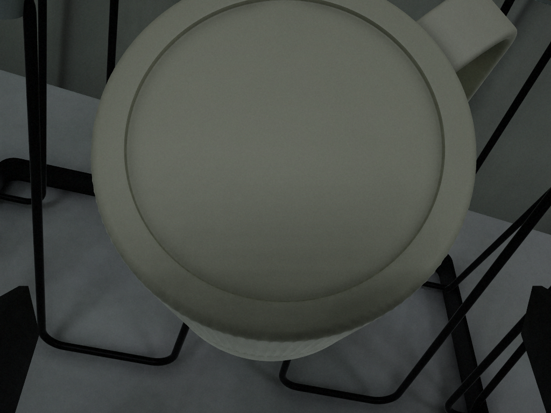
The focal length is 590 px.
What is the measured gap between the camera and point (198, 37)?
0.127m

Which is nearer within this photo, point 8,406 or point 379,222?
point 8,406

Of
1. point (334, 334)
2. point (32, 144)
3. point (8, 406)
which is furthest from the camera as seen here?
point (32, 144)

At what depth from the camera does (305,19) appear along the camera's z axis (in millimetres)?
130

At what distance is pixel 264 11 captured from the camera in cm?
13.0

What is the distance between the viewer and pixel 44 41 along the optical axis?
0.215 m

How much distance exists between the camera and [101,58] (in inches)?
13.47

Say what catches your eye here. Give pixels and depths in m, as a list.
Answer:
- cream mug [319,171]: 0.120 m
- black wire cup rack [38,142]: 0.158 m

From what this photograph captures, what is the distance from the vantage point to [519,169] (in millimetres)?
343

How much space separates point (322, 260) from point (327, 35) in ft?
0.164

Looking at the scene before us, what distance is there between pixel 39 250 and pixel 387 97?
0.122m

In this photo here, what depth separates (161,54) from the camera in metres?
0.126

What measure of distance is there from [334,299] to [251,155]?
3.4 cm

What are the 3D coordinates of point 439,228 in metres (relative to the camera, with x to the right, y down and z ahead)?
(0.033, 0.004, 0.116)

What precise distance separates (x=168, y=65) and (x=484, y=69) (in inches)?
3.28

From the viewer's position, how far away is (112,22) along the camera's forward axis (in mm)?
208

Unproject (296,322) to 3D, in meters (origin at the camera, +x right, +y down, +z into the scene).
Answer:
(0.004, 0.022, 0.110)

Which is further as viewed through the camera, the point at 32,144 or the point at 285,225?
the point at 32,144
